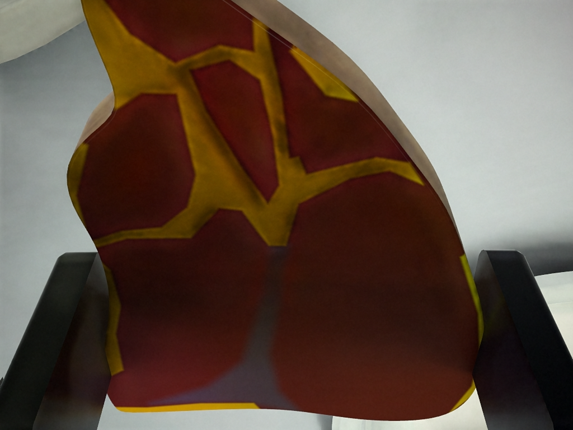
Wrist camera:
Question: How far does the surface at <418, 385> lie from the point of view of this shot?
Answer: 116 millimeters.

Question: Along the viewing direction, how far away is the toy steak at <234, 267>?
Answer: 98 millimeters.

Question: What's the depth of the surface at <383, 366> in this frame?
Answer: 112 millimeters.

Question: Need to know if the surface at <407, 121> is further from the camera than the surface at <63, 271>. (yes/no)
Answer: Yes.

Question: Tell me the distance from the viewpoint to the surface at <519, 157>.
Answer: 191 millimeters.

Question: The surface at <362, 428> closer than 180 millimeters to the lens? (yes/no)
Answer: No.

